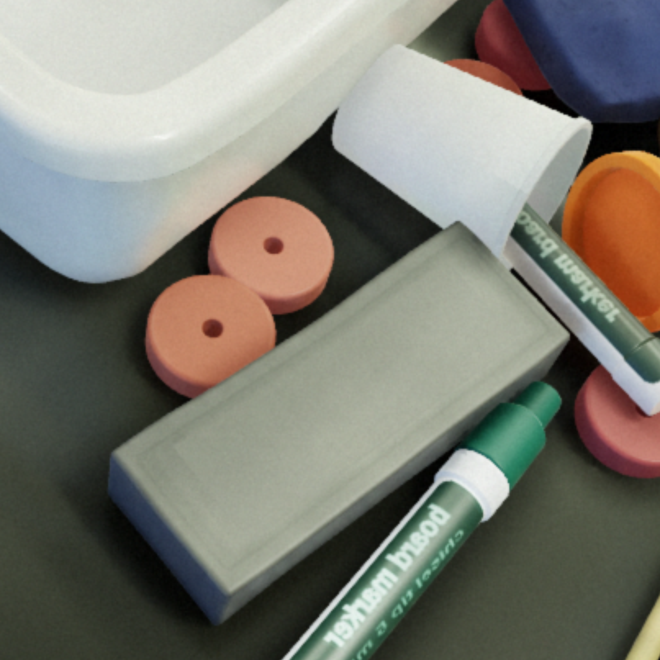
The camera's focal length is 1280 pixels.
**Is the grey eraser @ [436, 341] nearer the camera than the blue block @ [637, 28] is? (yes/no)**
yes

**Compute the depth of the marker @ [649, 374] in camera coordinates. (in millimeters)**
362 mm

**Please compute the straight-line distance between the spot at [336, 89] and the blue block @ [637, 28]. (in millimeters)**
127 mm

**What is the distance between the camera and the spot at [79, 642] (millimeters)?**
321 mm

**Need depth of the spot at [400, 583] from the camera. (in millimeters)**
327 mm

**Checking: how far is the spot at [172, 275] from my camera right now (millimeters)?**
381 mm

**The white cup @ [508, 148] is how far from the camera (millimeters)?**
366 mm

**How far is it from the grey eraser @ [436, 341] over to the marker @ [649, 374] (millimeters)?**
62 mm

